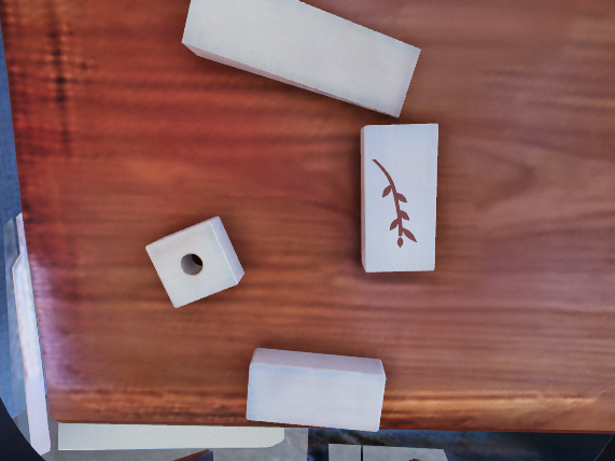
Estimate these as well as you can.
**Question:** What depth does the camera see the plain white rectangular block located at (299, 374) at? Measure in centimeters.
**Answer:** 17.0 cm

**Question:** The long wooden block located at (337, 52) — depth? Measure in centimeters.
**Answer:** 15.0 cm

**Question:** From the camera, how far is the small block located at (192, 287)? Measure in centimeters.
**Answer:** 16.4 cm

**Question:** Of the point at (170, 351) and the point at (458, 24), which is a longer way from the camera?
**Answer:** the point at (170, 351)

